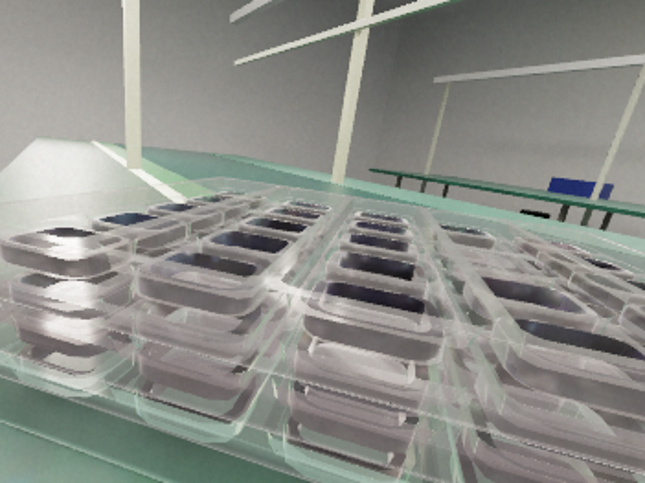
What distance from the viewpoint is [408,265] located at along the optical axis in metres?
0.210

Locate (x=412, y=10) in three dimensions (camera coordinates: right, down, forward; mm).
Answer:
(271, -741, 1298)

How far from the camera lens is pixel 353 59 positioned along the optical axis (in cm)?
155.2

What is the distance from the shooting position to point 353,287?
161mm

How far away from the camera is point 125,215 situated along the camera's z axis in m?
0.227

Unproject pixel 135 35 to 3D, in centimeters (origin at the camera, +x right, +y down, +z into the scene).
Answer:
(-56.4, -59.4, 105.0)

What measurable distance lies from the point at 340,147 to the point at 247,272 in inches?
59.52

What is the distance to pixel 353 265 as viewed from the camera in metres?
0.216

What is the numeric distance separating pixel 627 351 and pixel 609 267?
0.580 ft

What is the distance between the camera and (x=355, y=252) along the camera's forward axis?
0.216 metres

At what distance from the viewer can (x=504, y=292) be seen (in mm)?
207

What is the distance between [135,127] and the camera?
3.622 ft

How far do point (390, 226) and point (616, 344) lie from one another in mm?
186

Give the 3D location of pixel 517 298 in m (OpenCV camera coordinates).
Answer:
(0.101, 0.033, 0.207)

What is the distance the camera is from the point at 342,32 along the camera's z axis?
1.571m
